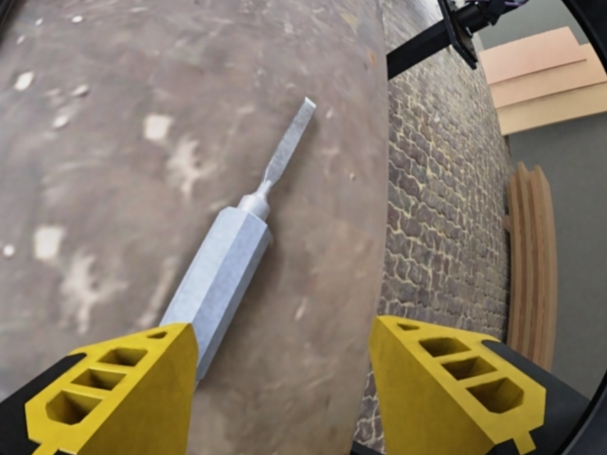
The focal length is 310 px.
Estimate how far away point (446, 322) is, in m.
1.57
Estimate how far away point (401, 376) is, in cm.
6.8
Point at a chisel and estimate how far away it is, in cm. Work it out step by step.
Location: (244, 231)
Edge pixels: (212, 226), (264, 251)
Apparent size = √((264 − 212)² + (251 − 226)²) = 58 px
Actual size ≈ 3.0 cm
Depth = focal length × actual size ÷ apparent size = 310 × 3.0 ÷ 58 = 16.0 cm
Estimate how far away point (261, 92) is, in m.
0.20
